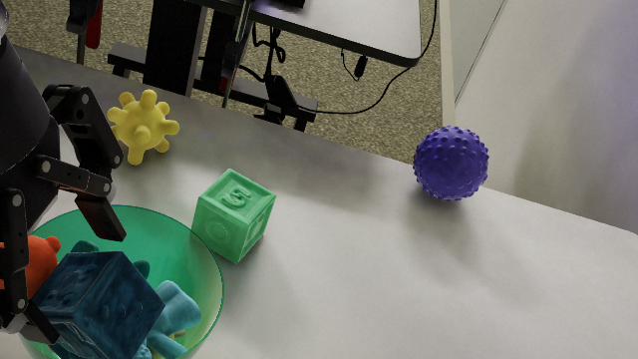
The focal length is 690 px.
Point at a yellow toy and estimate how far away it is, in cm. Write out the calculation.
Position in the image: (138, 136)
Edges: (126, 91), (158, 151)
Size in pixels = sqrt((158 - 126)^2 + (151 - 91)^2) = 68 px
Real size: about 6.8 cm
Distance = focal length * real size / size in pixels = 690 * 6.8 / 68 = 69.0 cm
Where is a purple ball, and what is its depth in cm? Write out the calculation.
Position in the image: (446, 175)
Edges: (446, 201), (454, 126)
Size in pixels = sqrt((454 - 446)^2 + (201 - 126)^2) = 75 px
Real size: about 8.5 cm
Distance = focal length * real size / size in pixels = 690 * 8.5 / 75 = 78.2 cm
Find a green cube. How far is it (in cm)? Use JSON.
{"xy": [230, 234], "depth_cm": 63.1}
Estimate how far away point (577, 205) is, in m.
1.132
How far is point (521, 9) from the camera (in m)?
1.740
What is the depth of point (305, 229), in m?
0.707
